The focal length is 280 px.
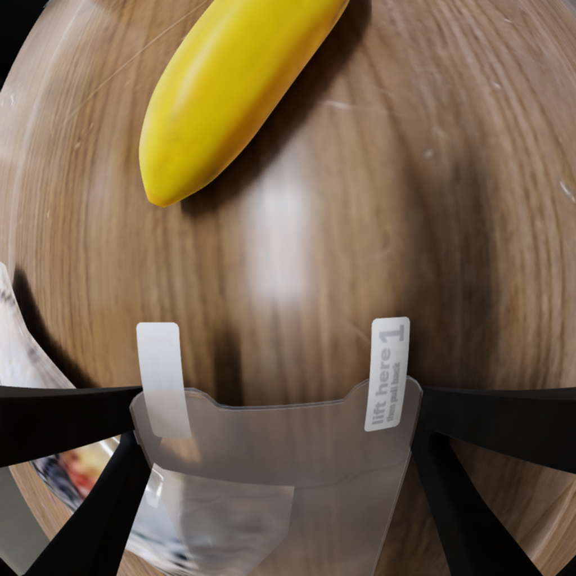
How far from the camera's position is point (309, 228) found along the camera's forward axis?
73 mm

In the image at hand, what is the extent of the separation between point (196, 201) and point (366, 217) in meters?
0.049

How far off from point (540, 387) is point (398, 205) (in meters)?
0.076

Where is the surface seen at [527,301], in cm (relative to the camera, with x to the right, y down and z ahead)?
(7.1, 0.4, 6.3)

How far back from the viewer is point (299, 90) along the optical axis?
72 millimetres

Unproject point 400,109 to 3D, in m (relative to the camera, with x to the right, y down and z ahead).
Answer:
(0.033, -0.052, 0.067)

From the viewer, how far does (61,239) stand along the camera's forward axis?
0.297 ft

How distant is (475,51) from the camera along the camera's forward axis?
60 mm

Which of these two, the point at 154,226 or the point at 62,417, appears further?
the point at 154,226

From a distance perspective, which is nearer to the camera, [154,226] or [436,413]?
[436,413]

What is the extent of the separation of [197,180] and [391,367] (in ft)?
0.205

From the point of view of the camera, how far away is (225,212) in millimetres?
77

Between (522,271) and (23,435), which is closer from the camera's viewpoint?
(23,435)

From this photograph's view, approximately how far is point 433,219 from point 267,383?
6.4cm

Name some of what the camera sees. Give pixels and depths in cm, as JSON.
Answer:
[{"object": "yellow banana", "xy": [223, 73], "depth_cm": 4.7}]

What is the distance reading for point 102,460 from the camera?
0.070 m

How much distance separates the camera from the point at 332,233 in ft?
0.237

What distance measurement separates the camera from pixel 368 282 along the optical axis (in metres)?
0.071
